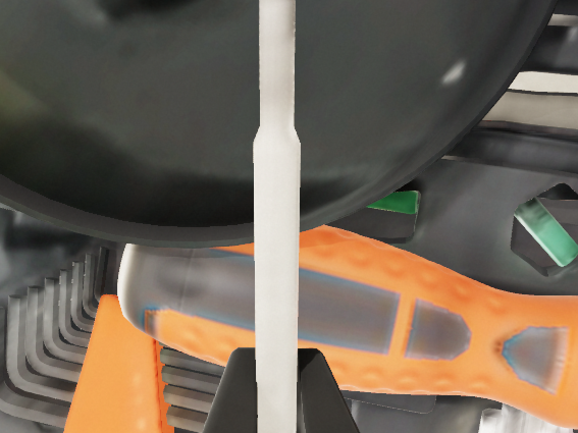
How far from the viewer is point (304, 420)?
10.3 centimetres

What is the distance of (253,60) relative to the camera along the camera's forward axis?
7.38 inches

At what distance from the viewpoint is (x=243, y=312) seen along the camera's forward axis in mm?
189

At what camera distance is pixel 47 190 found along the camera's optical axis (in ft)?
0.612

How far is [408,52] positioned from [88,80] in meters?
0.070

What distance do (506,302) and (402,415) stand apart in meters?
0.051

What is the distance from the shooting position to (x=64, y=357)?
0.796 ft

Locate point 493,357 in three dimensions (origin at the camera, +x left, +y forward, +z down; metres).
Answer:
(-0.045, 0.193, 0.031)

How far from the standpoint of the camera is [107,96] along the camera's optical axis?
0.186m

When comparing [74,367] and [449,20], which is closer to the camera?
[449,20]

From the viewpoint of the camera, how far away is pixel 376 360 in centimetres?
19.1

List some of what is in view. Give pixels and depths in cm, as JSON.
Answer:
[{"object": "thin screwdriver", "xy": [275, 373], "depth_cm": 10.8}]

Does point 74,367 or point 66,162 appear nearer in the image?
point 66,162

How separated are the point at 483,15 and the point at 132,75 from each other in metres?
0.077

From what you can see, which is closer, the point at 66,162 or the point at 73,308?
the point at 66,162

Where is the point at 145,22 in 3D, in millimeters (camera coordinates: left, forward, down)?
(31, 183, -41)

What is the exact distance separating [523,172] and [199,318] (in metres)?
0.083

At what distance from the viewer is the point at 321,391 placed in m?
0.108
